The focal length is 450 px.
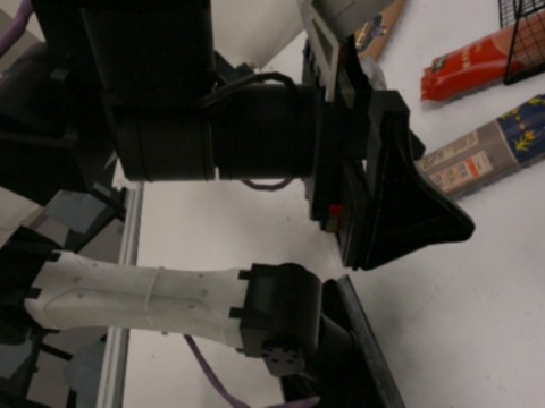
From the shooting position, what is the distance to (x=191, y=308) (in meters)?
0.402

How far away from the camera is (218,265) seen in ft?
2.528

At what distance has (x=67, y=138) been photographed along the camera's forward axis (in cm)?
23.7

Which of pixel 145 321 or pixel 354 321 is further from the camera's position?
pixel 354 321

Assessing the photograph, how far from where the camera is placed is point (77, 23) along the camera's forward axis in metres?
0.203

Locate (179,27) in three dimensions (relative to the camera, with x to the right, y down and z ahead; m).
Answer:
(-0.039, -0.075, 0.195)

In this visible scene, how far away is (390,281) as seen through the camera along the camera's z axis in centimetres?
50.9

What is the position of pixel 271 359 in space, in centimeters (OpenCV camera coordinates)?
(0.0, 14.0, 40.4)

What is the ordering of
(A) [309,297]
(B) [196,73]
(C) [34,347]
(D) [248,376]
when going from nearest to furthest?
(B) [196,73]
(A) [309,297]
(D) [248,376]
(C) [34,347]

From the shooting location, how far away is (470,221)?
26.5 cm

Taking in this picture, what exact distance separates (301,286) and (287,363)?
70 millimetres

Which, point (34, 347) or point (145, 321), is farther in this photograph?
point (34, 347)

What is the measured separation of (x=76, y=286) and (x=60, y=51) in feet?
0.859

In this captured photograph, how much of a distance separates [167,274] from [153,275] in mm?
12

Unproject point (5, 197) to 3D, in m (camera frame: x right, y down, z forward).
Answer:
(-0.161, -0.004, 0.286)

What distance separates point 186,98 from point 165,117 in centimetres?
2.5

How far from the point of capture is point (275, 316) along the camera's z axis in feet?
1.267

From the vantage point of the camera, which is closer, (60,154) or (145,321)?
(60,154)

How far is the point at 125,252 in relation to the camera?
112.9 centimetres

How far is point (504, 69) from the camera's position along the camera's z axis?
0.548m

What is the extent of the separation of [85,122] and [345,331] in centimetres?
34.6

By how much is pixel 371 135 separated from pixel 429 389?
0.297m

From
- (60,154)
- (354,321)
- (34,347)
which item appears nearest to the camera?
(60,154)
